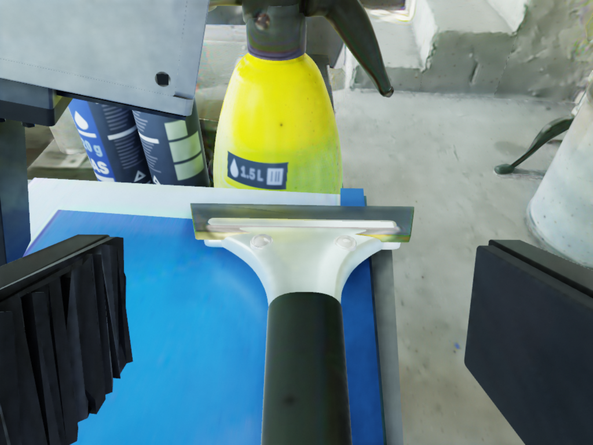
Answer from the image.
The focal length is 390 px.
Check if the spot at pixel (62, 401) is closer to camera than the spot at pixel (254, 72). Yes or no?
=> yes
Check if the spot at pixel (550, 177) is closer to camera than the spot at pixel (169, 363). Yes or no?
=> no
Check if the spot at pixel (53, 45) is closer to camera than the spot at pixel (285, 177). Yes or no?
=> yes
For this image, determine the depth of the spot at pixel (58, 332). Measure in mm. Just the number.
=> 59
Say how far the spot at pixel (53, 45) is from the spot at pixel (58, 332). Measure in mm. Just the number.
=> 89
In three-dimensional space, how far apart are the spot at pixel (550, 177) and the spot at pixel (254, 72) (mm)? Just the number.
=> 1202
